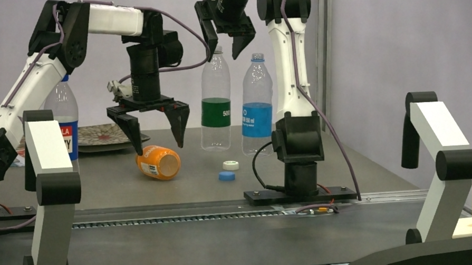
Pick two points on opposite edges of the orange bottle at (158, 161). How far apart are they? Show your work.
Actual size ≈ 6.2 cm
Edges: (154, 177), (162, 147)
Size in the image = √((162 - 154)² + (177 - 147)²) = 31 px
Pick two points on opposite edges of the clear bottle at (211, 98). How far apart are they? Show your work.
Actual size ≈ 6.2 cm
Edges: (201, 98), (230, 98)
Size in the image = 230 - 201 = 29 px
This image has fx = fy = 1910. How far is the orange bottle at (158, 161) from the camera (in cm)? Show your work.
Depth = focal length × actual size / size in the image = 1910 × 6.2 / 31 = 382.0 cm
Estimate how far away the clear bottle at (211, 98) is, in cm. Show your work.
Depth = focal length × actual size / size in the image = 1910 × 6.2 / 29 = 408.3 cm
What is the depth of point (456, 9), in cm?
369.0
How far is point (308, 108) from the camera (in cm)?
362.7
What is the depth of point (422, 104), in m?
2.98
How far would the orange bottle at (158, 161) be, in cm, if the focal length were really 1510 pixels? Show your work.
Depth = focal length × actual size / size in the image = 1510 × 6.2 / 31 = 302.0 cm
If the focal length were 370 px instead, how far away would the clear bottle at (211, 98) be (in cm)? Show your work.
Depth = focal length × actual size / size in the image = 370 × 6.2 / 29 = 79.1 cm
